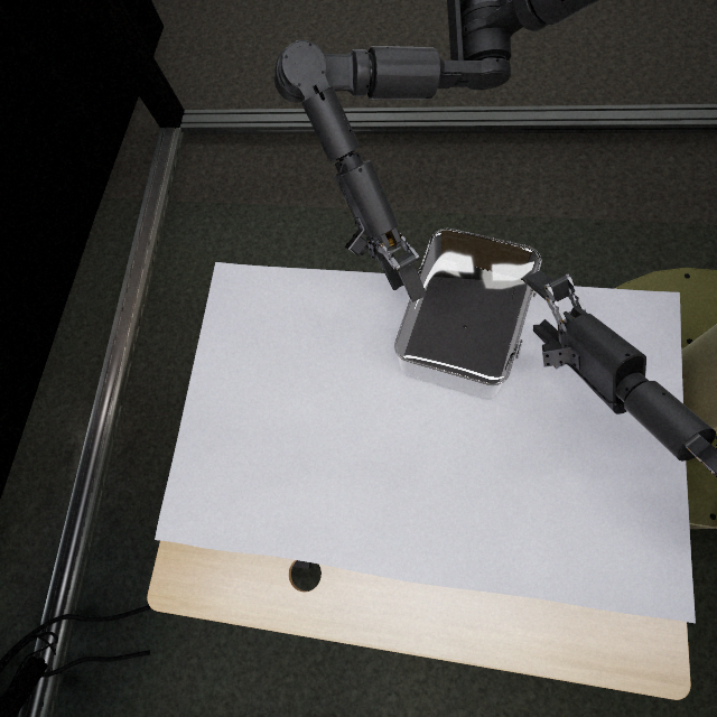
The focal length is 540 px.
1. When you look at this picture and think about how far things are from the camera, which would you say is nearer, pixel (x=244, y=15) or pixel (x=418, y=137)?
Pixel (x=418, y=137) sits closer.
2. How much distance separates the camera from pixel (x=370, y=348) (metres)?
Pixel (x=370, y=348) sits about 0.93 m away.
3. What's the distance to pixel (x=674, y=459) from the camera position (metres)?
About 0.81 m from the camera.
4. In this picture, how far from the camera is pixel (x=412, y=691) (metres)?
Somewhere near 1.36 m.
